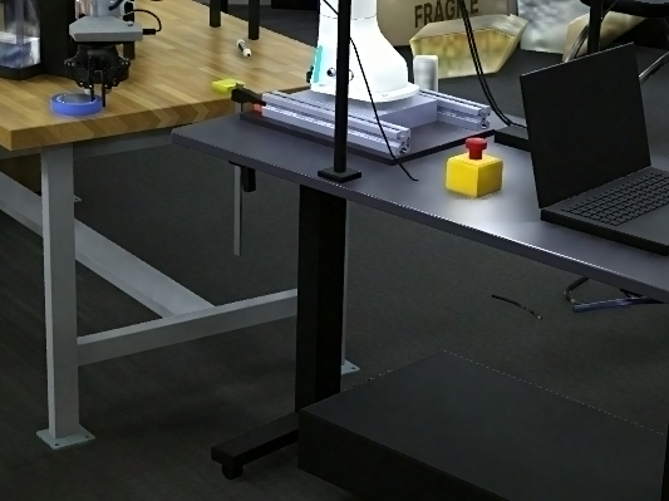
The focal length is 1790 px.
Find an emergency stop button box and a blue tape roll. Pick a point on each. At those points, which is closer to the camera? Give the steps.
Emergency stop button box: at (476, 183), depth ≈ 313.6 cm
Blue tape roll: at (77, 99), depth ≈ 367.5 cm
Compare the depths: 313.6 < 367.5
Answer: emergency stop button box
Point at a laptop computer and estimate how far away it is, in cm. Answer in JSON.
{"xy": [586, 155], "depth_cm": 314.0}
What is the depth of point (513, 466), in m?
3.330
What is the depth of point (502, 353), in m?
4.325
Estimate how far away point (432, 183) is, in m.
3.220
